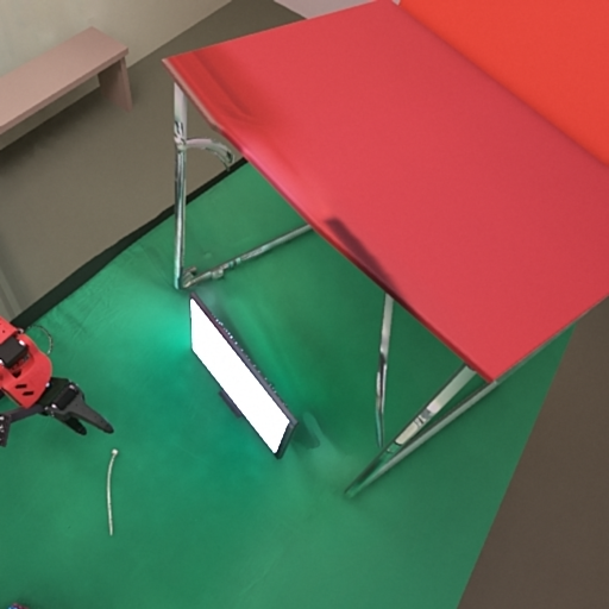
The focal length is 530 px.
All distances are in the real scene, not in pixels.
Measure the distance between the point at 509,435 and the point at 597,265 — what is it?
47.7 cm

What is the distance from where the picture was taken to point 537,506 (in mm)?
1648

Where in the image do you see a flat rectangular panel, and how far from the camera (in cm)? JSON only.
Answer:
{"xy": [259, 410], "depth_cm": 80.0}

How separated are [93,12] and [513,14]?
6.287 ft

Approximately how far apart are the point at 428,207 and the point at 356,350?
463 millimetres

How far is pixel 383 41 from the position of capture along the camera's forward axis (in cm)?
70.0

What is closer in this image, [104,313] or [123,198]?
[104,313]

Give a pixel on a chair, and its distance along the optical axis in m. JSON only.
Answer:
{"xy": [494, 137], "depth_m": 0.635}

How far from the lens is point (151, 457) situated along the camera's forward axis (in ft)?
2.732

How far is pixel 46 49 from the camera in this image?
77.24 inches

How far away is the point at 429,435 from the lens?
0.905 metres

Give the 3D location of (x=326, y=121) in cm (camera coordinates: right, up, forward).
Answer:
(2.5, 20.7, 60.3)

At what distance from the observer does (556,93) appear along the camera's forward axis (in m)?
0.650

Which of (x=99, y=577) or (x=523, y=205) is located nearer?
(x=523, y=205)

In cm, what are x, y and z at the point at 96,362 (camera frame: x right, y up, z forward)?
(-34.9, -9.7, 89.7)

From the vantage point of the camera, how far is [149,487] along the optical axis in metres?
0.810

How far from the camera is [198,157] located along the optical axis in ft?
7.102

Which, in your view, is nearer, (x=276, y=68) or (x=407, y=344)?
(x=276, y=68)

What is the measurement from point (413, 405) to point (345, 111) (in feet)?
1.766
